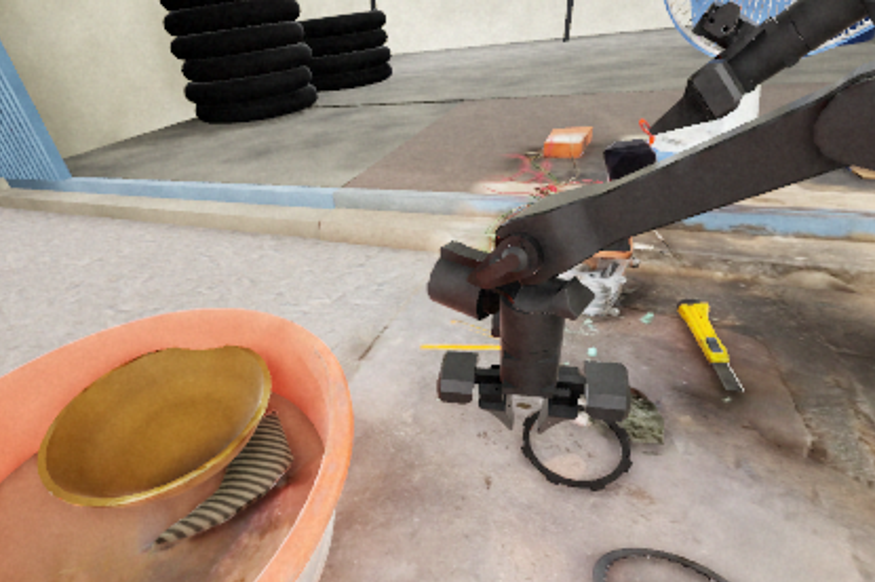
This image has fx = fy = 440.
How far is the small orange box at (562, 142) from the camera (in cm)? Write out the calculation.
Real size ~ 11.3 cm
Opposite edges: (544, 144), (590, 140)
Size in pixels = sqrt((590 - 544)**2 + (144 - 140)**2) = 46 px
Distance = focal length * real size / size in pixels = 440 * 11.3 / 46 = 108.1 cm
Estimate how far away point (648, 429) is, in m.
0.511
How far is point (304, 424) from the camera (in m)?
0.530
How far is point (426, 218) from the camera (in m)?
1.008
